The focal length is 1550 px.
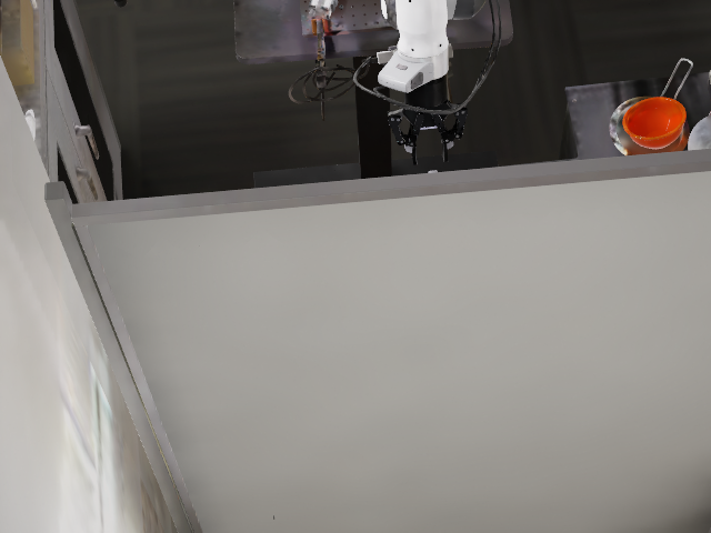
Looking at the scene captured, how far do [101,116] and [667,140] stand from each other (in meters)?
1.690

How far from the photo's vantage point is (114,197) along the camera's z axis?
391.2 centimetres

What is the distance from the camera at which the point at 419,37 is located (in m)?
2.550

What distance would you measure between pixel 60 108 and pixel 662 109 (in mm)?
1248

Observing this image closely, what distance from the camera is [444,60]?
2596 millimetres

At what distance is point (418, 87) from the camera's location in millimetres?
2610

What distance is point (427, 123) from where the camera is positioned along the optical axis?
267.5 centimetres

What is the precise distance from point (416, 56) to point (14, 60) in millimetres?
804

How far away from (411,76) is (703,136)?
492 millimetres

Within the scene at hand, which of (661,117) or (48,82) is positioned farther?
(48,82)

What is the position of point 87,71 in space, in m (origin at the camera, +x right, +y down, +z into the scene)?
(-0.632, -0.459, 3.659)

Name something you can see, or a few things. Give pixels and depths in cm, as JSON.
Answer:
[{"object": "orange bowl", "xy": [664, 124], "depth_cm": 266.6}, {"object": "cabinet door", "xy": [62, 156], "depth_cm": 314.2}]

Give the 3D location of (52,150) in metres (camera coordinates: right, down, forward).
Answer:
(-0.589, -0.226, 3.025)

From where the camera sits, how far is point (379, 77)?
2.583m

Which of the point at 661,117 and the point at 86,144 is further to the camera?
the point at 86,144

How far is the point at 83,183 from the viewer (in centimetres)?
339.3

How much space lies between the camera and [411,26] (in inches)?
100.05

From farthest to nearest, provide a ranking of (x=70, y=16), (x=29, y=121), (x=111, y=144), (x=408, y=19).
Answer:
1. (x=111, y=144)
2. (x=70, y=16)
3. (x=29, y=121)
4. (x=408, y=19)
